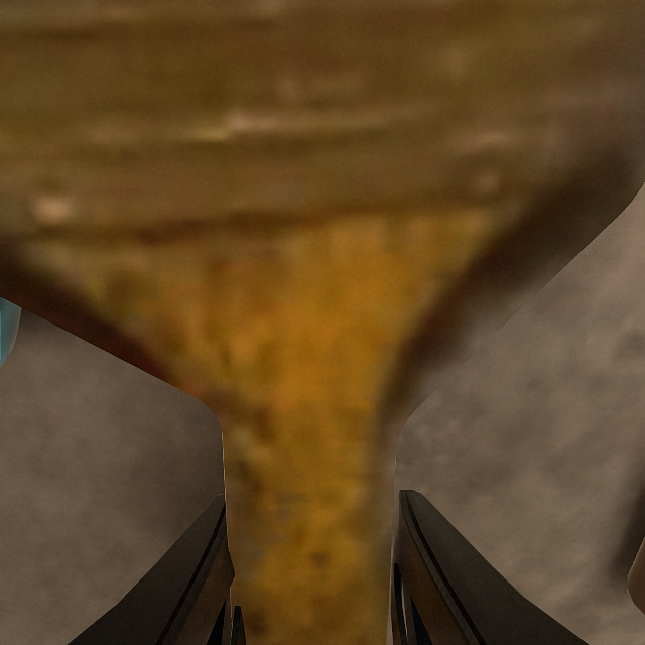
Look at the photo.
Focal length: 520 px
**distance camera pixel 85,206
Use metres.**
0.057 metres

**Distance of pixel 85,206 relative to pixel 284,269? Use metres.**
0.023 metres

**So how far away from us is pixel 284,269 in this picture? Use metres.**
0.062 metres

**Estimate the true distance between pixel 331,428 and pixel 382,528. Use metres.**
0.021 metres

**depth of pixel 264,280
Use metres.**
0.063 metres

**How far is pixel 382,528 from me, looking through this camera? Use metres.**
0.080 metres

